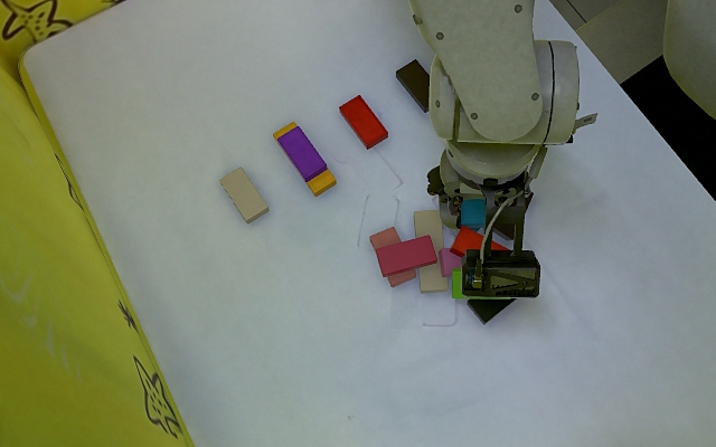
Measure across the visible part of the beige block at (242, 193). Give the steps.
Actual span ≈ 6.2 cm
Opposite edges: (229, 173), (259, 217)
Apparent span = sqrt((259 - 229)^2 + (217 - 173)^2) = 53 px
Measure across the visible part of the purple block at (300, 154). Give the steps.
Actual span ≈ 3.0 cm
Opposite edges: (291, 161), (313, 146)
Apparent span = sqrt((313 - 291)^2 + (161 - 146)^2) = 27 px
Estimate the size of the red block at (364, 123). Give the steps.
Actual span ≈ 6.1 cm
Opposite edges: (348, 101), (379, 142)
Apparent span = sqrt((379 - 348)^2 + (142 - 101)^2) = 51 px
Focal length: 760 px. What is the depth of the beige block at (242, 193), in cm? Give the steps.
Distance = focal length * actual span / apparent span = 760 * 6.2 / 53 = 88.9 cm
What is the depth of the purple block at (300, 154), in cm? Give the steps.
Distance = focal length * actual span / apparent span = 760 * 3.0 / 27 = 84.4 cm
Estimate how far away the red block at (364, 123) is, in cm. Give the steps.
Distance = focal length * actual span / apparent span = 760 * 6.1 / 51 = 90.9 cm
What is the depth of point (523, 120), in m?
0.523
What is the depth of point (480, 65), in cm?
50.6
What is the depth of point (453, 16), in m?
0.492
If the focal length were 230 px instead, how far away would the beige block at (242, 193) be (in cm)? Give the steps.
Distance = focal length * actual span / apparent span = 230 * 6.2 / 53 = 26.9 cm
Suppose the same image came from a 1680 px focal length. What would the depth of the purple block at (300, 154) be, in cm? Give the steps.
Distance = focal length * actual span / apparent span = 1680 * 3.0 / 27 = 186.7 cm
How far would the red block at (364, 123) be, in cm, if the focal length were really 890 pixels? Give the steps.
Distance = focal length * actual span / apparent span = 890 * 6.1 / 51 = 106.5 cm
